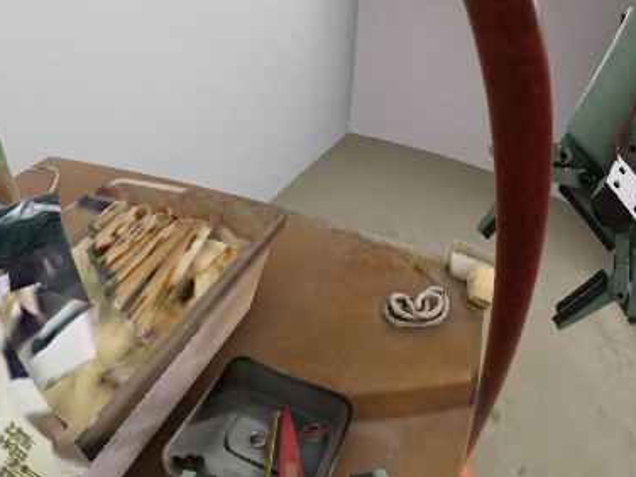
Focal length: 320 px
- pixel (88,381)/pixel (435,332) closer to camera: Pixel (88,381).
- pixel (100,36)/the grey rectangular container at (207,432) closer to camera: The grey rectangular container at (207,432).
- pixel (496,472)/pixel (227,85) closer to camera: Pixel (496,472).
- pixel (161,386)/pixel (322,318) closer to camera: Pixel (161,386).
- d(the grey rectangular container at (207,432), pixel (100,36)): 0.963 m.
